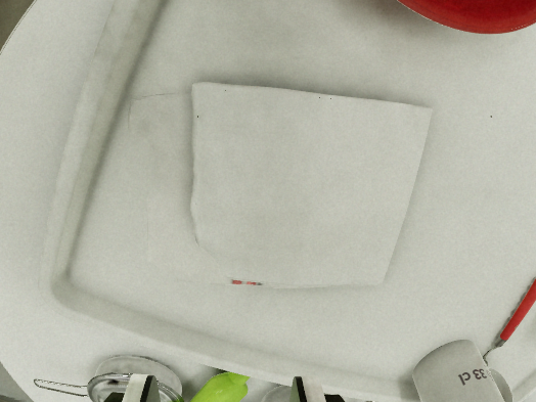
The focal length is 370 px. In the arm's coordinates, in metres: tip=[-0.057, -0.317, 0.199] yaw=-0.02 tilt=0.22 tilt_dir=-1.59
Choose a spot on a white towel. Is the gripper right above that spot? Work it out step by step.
White towel: at (266, 215)
Spot straight below the gripper: (228, 182)
Error right in the picture: about 0.023 m
Error up in the picture: about -0.022 m
Picture right, in the arm's axes = (cos(yaw), sin(yaw)) = (cos(-0.02), sin(-0.02)) = (1.000, -0.020)
Picture up, in the arm's axes = (-sin(yaw), cos(yaw)) = (0.020, 1.000)
Move = error right * picture right + error up * picture up = 0.023 * (1.000, -0.020) + (-0.022) * (0.020, 1.000) = (0.023, -0.022) m
New position = tip + move = (-0.057, -0.317) + (0.023, -0.022) = (-0.034, -0.339) m
Distance to move = sqrt(0.023^2 + (-0.022)^2) = 0.032 m
Lined up (within 0.02 m)? 0.032 >= 0.02, so no
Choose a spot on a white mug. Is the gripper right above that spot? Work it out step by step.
White mug: at (451, 387)
Spot straight below the gripper: (228, 182)
Error right in the picture: about 0.213 m
Error up in the picture: about -0.192 m
Picture right, in the arm's axes = (cos(yaw), sin(yaw)) = (cos(-0.02), sin(-0.02)) = (1.000, -0.020)
Picture up, in the arm's axes = (-sin(yaw), cos(yaw)) = (0.020, 1.000)
Move = error right * picture right + error up * picture up = 0.213 * (1.000, -0.020) + (-0.192) * (0.020, 1.000) = (0.209, -0.196) m
New position = tip + move = (-0.057, -0.317) + (0.209, -0.196) = (0.152, -0.513) m
Distance to move = sqrt(0.209^2 + (-0.196)^2) = 0.287 m
Lined up (within 0.02 m)? 0.287 >= 0.02, so no
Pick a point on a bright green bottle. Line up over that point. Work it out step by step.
Bright green bottle: at (220, 397)
Spot straight below the gripper: (228, 182)
Error right in the picture: about -0.008 m
Error up in the picture: about -0.209 m
Picture right, in the arm's axes = (cos(yaw), sin(yaw)) = (cos(-0.02), sin(-0.02)) = (1.000, -0.020)
Picture up, in the arm's axes = (-sin(yaw), cos(yaw)) = (0.020, 1.000)
Move = error right * picture right + error up * picture up = -0.008 * (1.000, -0.020) + (-0.209) * (0.020, 1.000) = (-0.012, -0.209) m
New position = tip + move = (-0.057, -0.317) + (-0.012, -0.209) = (-0.069, -0.526) m
Distance to move = sqrt((-0.012)^2 + (-0.209)^2) = 0.209 m
Already lined up (within 0.02 m)? 0.209 >= 0.02, so no
